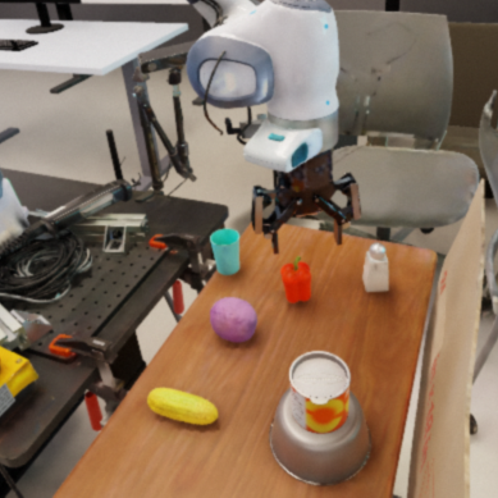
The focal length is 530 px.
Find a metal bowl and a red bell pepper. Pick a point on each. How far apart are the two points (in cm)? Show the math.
Metal bowl: pixel (333, 465), depth ≈ 56.2 cm
Red bell pepper: pixel (291, 274), depth ≈ 78.9 cm
Offset in the image plane ≈ 17.0 cm
Depth offset = 78.9 - 56.2 = 22.7 cm
Total distance = sqrt(offset in the image plane^2 + depth offset^2) = sqrt(17.0^2 + 22.7^2) = 28.4 cm
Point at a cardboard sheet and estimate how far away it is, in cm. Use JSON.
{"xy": [438, 380], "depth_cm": 64.5}
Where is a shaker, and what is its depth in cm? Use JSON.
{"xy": [375, 251], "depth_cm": 79.6}
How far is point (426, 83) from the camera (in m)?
1.683
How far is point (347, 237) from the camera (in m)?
0.957
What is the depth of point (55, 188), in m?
1.219
